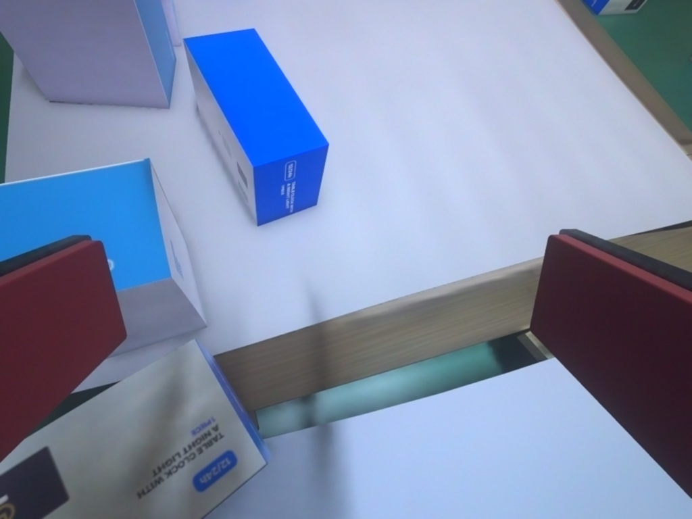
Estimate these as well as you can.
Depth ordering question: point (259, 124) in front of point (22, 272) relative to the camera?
no
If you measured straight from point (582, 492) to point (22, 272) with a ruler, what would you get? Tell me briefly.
From point (582, 492) to point (22, 272) it is 430 mm.
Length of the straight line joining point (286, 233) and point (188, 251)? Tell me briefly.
distance from point (286, 233) to point (188, 251) is roughly 97 mm
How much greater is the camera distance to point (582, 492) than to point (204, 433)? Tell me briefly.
With point (204, 433) set to zero depth, point (582, 492) sits at 98 mm.
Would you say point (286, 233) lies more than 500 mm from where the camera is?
no
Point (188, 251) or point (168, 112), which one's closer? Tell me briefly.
Depth-wise, of point (168, 112) and point (188, 251), the nearer is point (188, 251).
